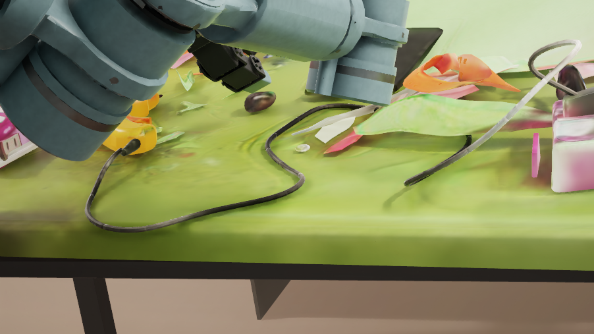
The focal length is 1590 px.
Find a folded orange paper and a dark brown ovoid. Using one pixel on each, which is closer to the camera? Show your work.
Folded orange paper: pixel (469, 63), depth ≈ 126.6 cm
Dark brown ovoid: pixel (259, 98), depth ≈ 140.4 cm
Compare the depths: 126.6 < 140.4
Closer: folded orange paper
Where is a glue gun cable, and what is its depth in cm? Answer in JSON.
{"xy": [120, 228], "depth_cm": 118.9}
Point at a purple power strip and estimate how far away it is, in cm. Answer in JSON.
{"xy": [584, 152], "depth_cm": 113.3}
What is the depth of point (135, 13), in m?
0.927
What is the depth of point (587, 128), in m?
1.160
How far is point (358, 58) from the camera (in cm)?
112.6
